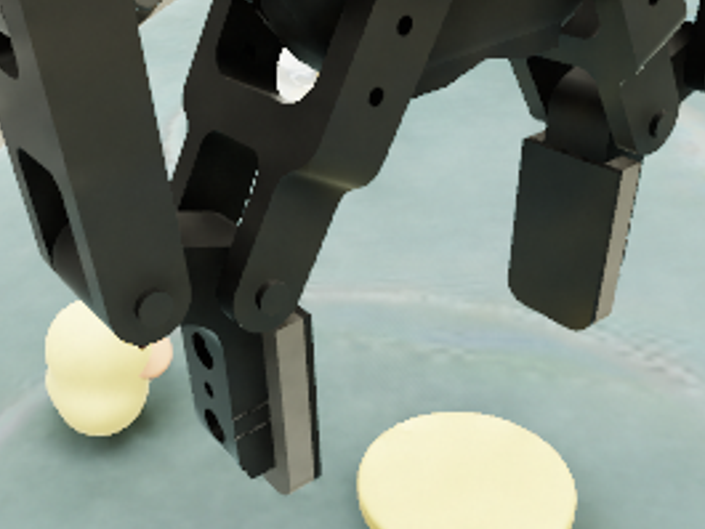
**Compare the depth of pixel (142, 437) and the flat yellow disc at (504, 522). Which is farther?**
pixel (142, 437)

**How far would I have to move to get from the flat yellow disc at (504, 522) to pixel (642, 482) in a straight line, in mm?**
39 mm

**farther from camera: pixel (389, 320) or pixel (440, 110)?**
pixel (440, 110)

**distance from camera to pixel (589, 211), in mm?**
172 mm

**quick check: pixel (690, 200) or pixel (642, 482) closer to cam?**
pixel (642, 482)

